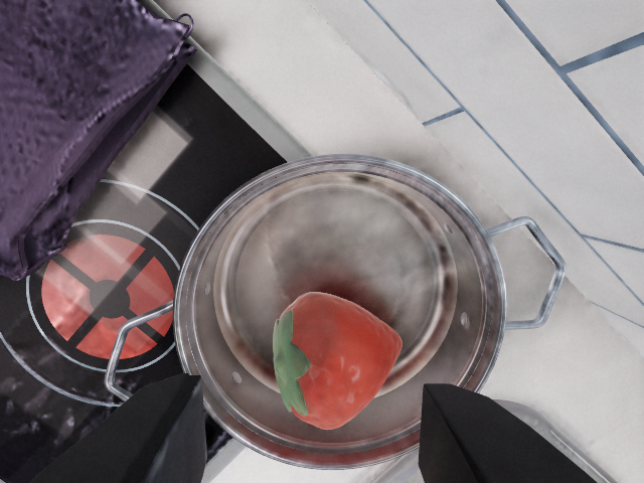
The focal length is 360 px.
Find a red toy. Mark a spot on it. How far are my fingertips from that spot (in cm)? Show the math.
Where the fingertips would meet: at (319, 434), depth ≈ 7.8 cm
Red toy: at (344, 354), depth ≈ 10.1 cm
Ahead = object depth − fingertip depth = 10.1 − 7.8 = 2.3 cm
Right of the fingertips ≈ 0.7 cm
Down from the fingertips ≈ -1.0 cm
Total distance = √(ahead² + right² + down²) = √(2.3² + 0.7² + (-1.0)²) = 2.6 cm
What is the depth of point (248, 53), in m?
0.124
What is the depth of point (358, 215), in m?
0.130
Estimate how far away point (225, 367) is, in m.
0.124
